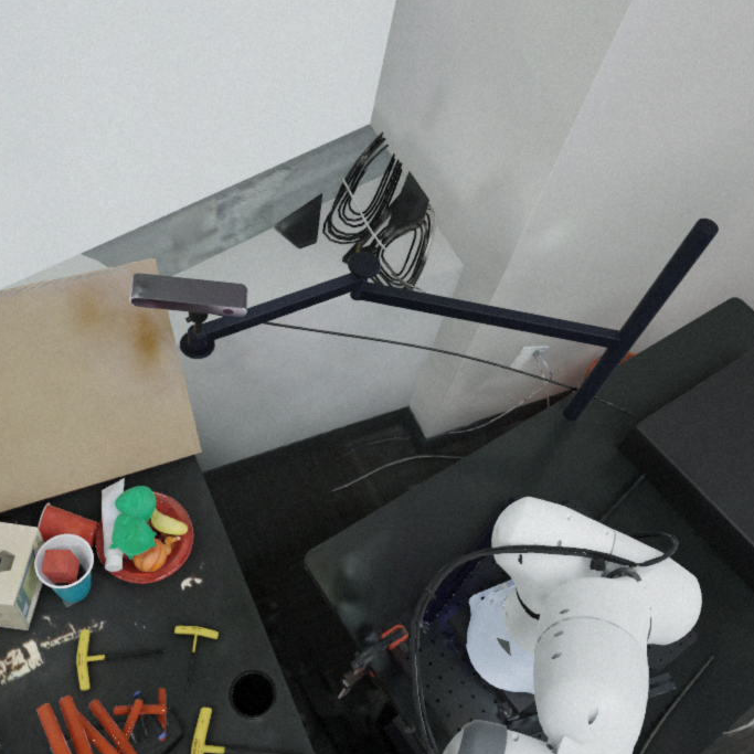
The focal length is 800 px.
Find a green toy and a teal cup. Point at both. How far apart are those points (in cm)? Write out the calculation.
Green toy: pixel (130, 505), depth ≈ 144.1 cm
Teal cup: pixel (72, 591), depth ≈ 139.2 cm
Offset across the image ≈ 16.9 cm
Depth offset = 144.1 - 139.2 = 4.9 cm
Straight-line distance = √(offset across the image² + depth offset²) = √(16.9² + 4.9²) = 17.6 cm
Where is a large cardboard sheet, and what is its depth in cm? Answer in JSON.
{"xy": [53, 379], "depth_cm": 145.1}
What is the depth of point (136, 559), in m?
1.438
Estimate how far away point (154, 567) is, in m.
1.442
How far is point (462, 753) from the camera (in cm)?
73.6
